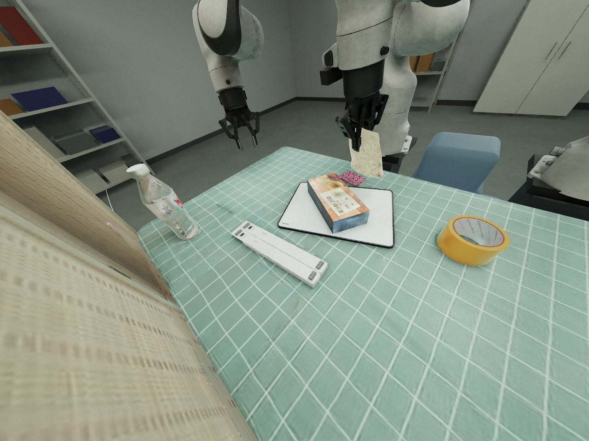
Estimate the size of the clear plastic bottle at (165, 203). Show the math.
Real span ≈ 19.1 cm
Edge pixels: (138, 178), (196, 233)
Apparent span = √((196 - 138)² + (233 - 178)²) = 80 px
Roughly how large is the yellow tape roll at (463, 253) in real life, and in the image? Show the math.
Real span ≈ 10.6 cm
Edge pixels: (459, 262), (487, 219)
Apparent span = √((487 - 459)² + (262 - 219)²) = 51 px
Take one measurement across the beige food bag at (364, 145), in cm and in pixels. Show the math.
Real span ≈ 12.7 cm
Edge pixels: (362, 128), (368, 176)
Apparent span = √((368 - 362)² + (176 - 128)²) = 48 px
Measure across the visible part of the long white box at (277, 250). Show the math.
Real span ≈ 6.2 cm
Edge pixels: (271, 261), (285, 240)
Apparent span = √((285 - 271)² + (261 - 240)²) = 25 px
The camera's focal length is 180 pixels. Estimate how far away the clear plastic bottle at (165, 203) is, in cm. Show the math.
Distance = focal length × real span / apparent span = 180 × 19.1 / 80 = 43.0 cm
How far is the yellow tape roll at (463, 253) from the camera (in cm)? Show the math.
Distance = focal length × real span / apparent span = 180 × 10.6 / 51 = 37.4 cm
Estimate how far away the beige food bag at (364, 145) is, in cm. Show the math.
Distance = focal length × real span / apparent span = 180 × 12.7 / 48 = 47.6 cm
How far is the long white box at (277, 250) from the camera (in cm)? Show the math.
Distance = focal length × real span / apparent span = 180 × 6.2 / 25 = 44.6 cm
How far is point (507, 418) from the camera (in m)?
0.22
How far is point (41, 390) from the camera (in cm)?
11.1
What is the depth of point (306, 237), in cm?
46.0
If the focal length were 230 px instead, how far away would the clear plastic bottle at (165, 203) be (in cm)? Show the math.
Distance = focal length × real span / apparent span = 230 × 19.1 / 80 = 54.9 cm
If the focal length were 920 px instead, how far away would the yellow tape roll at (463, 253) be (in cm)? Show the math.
Distance = focal length × real span / apparent span = 920 × 10.6 / 51 = 191.2 cm
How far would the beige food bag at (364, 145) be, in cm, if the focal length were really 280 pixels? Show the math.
Distance = focal length × real span / apparent span = 280 × 12.7 / 48 = 74.1 cm
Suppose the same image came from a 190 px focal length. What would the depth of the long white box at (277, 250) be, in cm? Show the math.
Distance = focal length × real span / apparent span = 190 × 6.2 / 25 = 47.1 cm
